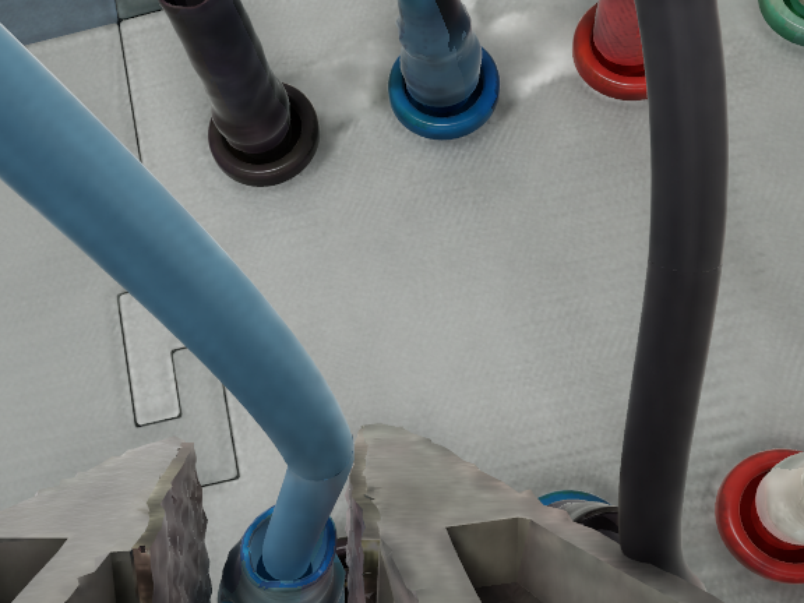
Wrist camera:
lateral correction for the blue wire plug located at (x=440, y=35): Right
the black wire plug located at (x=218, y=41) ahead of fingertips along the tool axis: 4 centimetres
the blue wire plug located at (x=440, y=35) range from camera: 11 centimetres
